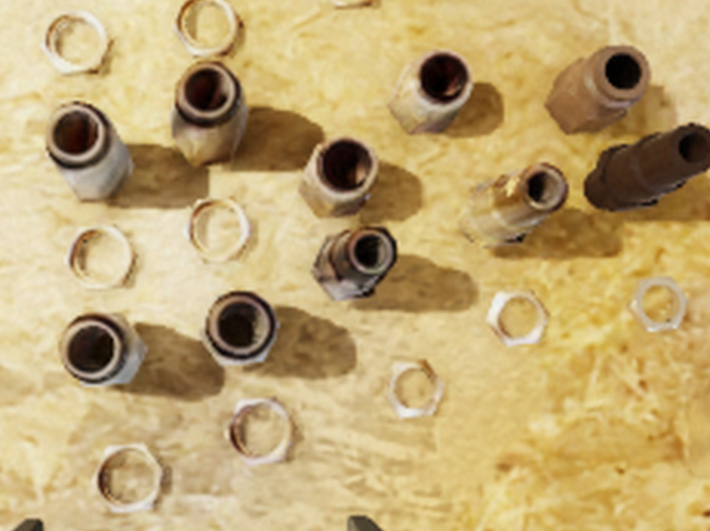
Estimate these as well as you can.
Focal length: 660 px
**Tell me how far into the scene the point at 459,62 sits, measured from the camera. Report lengths in millimetres. Number only.**
272

**Tell me how far into the scene the dark brown bushing at 634,179 sits, measured from the camera. Report lengths in millimetres. Number only.**
272

**Tell me how far into the scene the point at 554,93 sits, measured from the camera. Report lengths in millimetres. Number only.**
301

**Tell me how far into the scene the point at 394,115 sits, measured from the camera. Report lengths in millimetres. Number only.**
288

**Tell me how far into the scene the point at 361,185 sits, measured from the camera. Report lengths in millimetres. Number only.**
250

**Tell me how far into the scene the point at 484,237 sits, measured from the camera. Report lengths in millimetres. Number only.**
270

